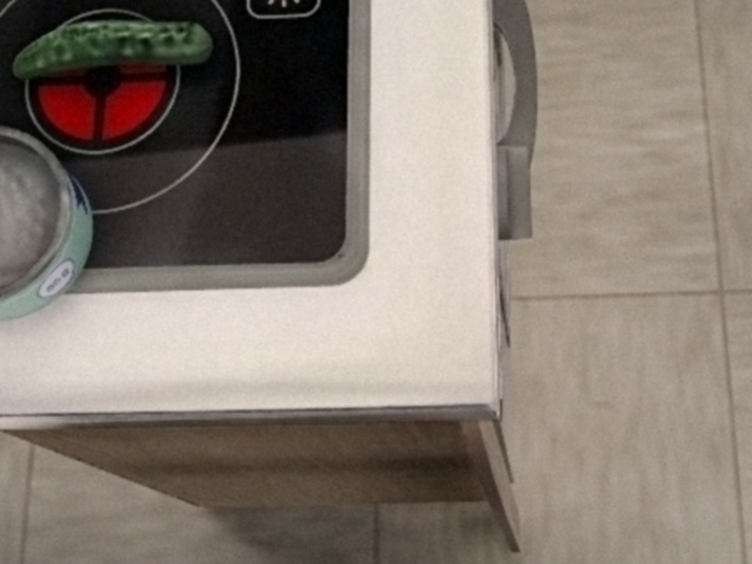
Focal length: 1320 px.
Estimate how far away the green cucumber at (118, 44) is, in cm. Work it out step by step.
Real size ~ 7.5 cm
Opposite edges: (18, 53), (209, 36)
Size in the image = sqrt((209 - 18)**2 + (53 - 36)**2) = 192 px
Depth = focal length * real size / size in the image = 1320 * 7.5 / 192 = 51.6 cm
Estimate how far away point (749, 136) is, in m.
1.21
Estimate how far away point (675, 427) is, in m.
1.12
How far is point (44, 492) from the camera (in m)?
1.14
